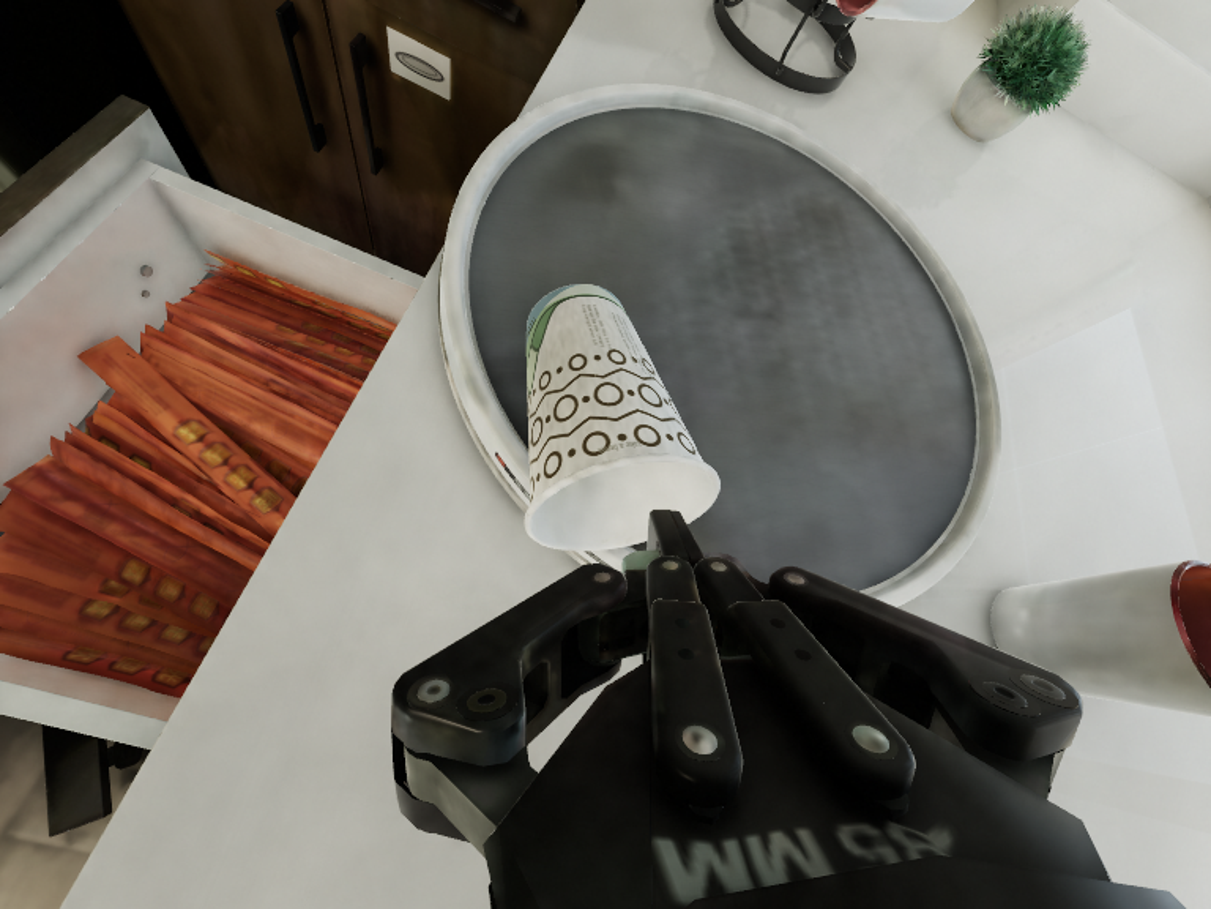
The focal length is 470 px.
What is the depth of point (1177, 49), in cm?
68.3
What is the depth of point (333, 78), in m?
0.771
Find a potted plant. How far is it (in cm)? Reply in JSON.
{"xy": [1044, 51], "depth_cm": 54.5}
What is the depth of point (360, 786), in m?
0.221
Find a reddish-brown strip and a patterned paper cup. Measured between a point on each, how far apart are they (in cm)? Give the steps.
Reddish-brown strip: pixel (177, 639), depth ≈ 32.3 cm
Patterned paper cup: pixel (598, 441), depth ≈ 18.8 cm
Difference in the image plane ≈ 31.8 cm
Depth difference = 32.3 − 18.8 = 13.5 cm
Distance = √(difference in the image plane² + depth difference²) = √(31.8² + 13.5²) = 34.5 cm
